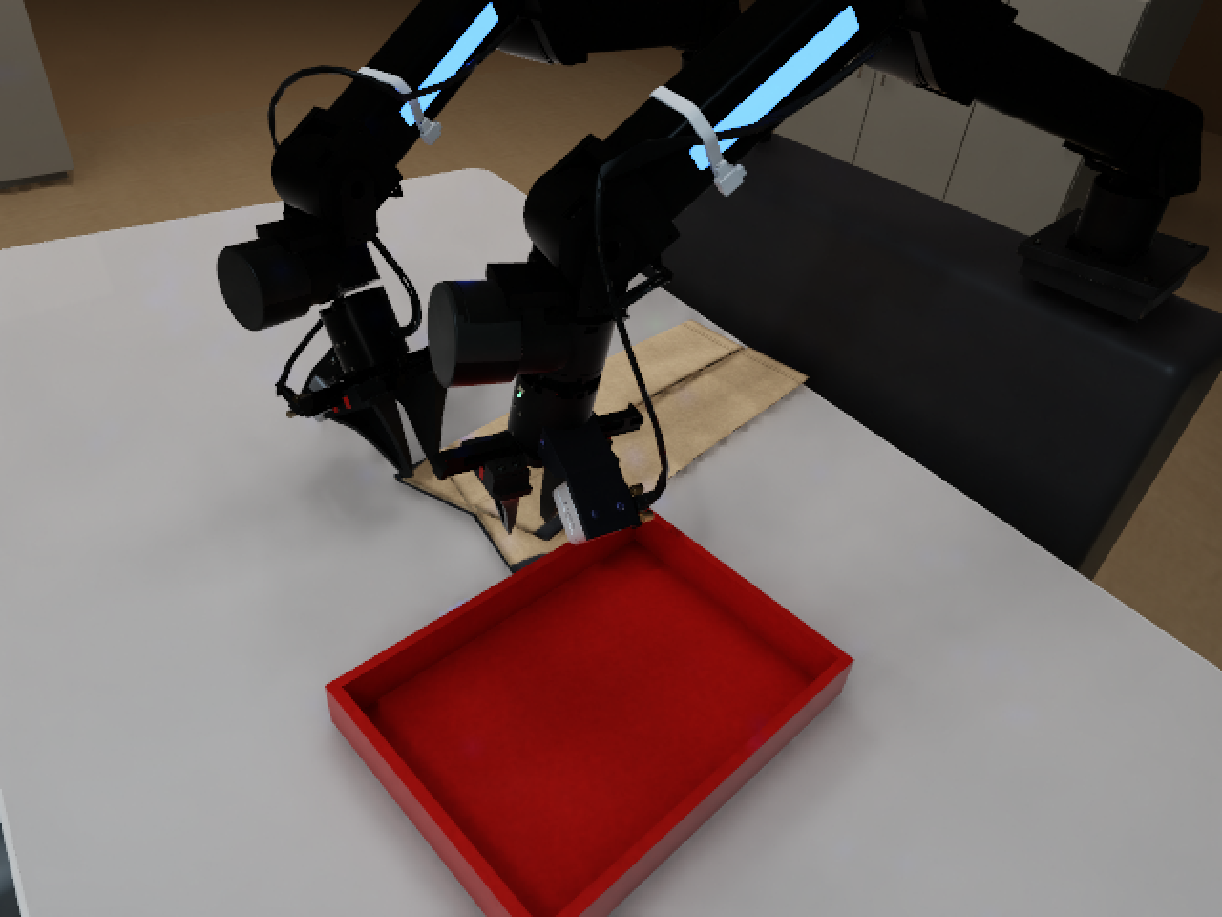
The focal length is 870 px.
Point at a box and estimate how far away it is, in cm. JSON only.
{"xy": [527, 795], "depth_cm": 55.2}
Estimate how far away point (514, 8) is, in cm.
72.0
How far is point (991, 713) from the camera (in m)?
0.636
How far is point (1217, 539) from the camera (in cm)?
196.3
